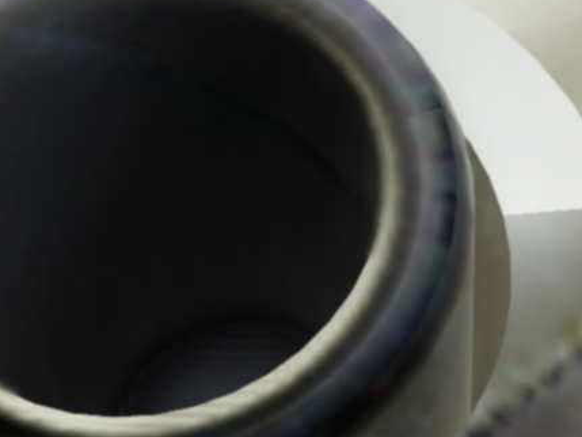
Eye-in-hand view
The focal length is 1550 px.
Compare the depth of point (296,213) and point (198,331); which is closer to the camera?
=> point (296,213)
Point (384,234) is it farther from camera than the white cylinder at pixel (265,217)?
=> No.
Check if point (513,352) is closer to camera than point (170,239).
=> Yes.
In this picture, how far from the camera is point (527,425), in millimetres? Leave out the unit.
=> 73
How far are point (472,46) and the white cylinder at pixel (265,217) from each other, in millimetres? Leave out the unit.
=> 18
Need depth of point (472,46) from the camera. Report lengths in millimetres. Leave out the unit.
=> 81
How far apart, point to point, are point (527,425) and point (296,213), in millimetres? Leave out the unit.
=> 21
